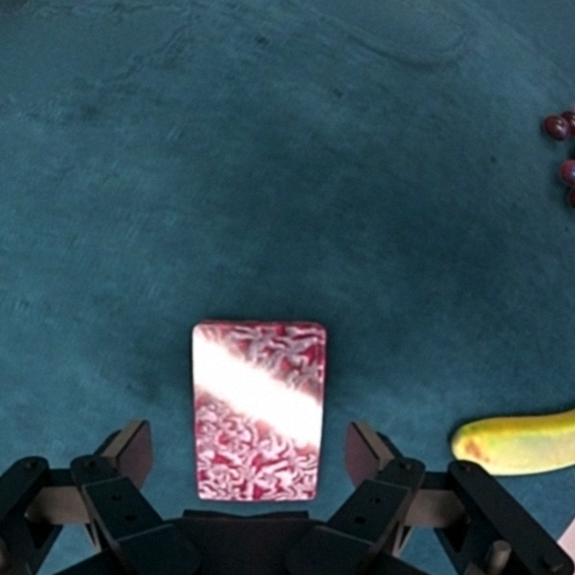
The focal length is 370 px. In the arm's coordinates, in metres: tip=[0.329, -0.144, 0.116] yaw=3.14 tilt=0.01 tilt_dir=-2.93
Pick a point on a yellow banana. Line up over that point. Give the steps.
Yellow banana: at (551, 447)
Going straight down, the gripper lands at: (248, 425)
Gap right in the picture ≈ 0.176 m
Gap up in the picture ≈ -0.025 m
Picture right, in the arm's axes = (cos(yaw), sin(yaw)) = (cos(3.14), sin(3.14)) = (-1.000, 0.002)
Picture up, in the arm's axes = (-sin(yaw), cos(yaw)) = (-0.002, -1.000)
Move = gap right * picture right + gap up * picture up = 0.176 * (-1.000, 0.002) + (-0.025) * (-0.002, -1.000) = (-0.176, 0.025) m
Target = tip + move = (0.329, -0.144) + (-0.176, 0.025) = (0.153, -0.119) m
Length of the move = sqrt((-0.176)^2 + 0.025^2) = 0.178 m
Lined up already (within 0.02 m)? 0.178 >= 0.02, so no
